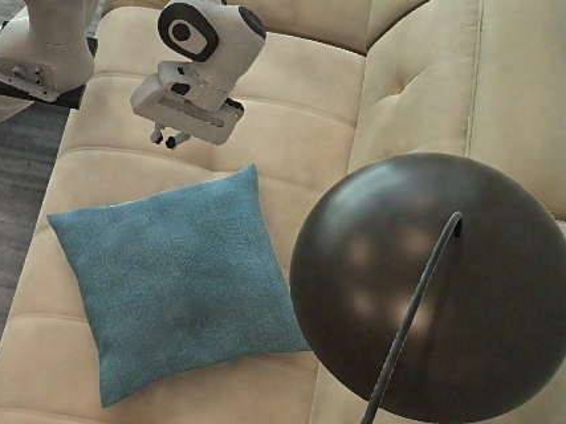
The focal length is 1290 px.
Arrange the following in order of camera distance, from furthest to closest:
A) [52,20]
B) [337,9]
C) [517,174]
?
[337,9] → [52,20] → [517,174]

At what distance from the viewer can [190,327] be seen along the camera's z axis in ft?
7.74

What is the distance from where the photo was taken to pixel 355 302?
156.7cm

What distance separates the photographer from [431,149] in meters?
2.45

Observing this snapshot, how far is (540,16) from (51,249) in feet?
3.45

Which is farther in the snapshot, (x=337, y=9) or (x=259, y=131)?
(x=337, y=9)

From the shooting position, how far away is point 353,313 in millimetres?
1567

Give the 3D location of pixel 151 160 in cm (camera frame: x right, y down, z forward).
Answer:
(-27.0, -10.5, 265.5)

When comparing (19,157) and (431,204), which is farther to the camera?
(19,157)

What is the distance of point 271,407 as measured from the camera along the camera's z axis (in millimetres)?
2414

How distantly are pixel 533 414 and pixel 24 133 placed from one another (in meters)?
1.60

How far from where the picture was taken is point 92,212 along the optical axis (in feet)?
8.17

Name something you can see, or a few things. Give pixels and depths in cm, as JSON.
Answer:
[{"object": "black floor lamp", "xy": [443, 323], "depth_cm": 154.2}, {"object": "blue cushion", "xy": [180, 249], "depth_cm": 240.0}]

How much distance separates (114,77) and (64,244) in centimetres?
45.3

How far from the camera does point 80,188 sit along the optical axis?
8.597 feet

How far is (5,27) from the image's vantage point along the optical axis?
8.729 feet

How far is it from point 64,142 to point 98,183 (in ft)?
0.56

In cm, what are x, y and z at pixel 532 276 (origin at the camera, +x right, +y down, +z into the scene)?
(30.6, 7.9, 158.6)
